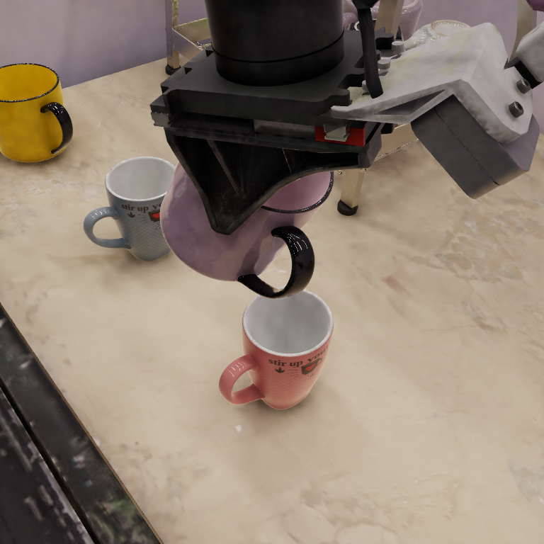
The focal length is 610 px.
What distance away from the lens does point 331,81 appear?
248 millimetres

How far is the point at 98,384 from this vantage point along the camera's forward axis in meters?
0.52

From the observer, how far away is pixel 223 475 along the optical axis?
471 millimetres

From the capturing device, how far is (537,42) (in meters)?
0.23

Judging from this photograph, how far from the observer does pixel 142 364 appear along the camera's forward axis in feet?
1.77

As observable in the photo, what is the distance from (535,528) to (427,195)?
39.5 centimetres

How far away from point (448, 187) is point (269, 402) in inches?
15.19

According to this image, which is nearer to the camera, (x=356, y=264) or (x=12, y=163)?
(x=356, y=264)

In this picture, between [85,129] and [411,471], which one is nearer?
[411,471]

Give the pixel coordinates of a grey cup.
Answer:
[138, 201]

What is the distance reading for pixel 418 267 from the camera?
0.64 m

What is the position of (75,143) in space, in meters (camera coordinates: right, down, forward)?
(-0.247, -0.162, 0.772)

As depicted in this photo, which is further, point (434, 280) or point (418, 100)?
point (434, 280)

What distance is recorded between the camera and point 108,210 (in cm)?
57.3

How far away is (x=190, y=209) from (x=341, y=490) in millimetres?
250

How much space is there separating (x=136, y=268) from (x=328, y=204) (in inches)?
9.19

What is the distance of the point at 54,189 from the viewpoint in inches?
27.77

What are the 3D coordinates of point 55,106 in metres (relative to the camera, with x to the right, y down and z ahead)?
(-0.239, -0.183, 0.679)
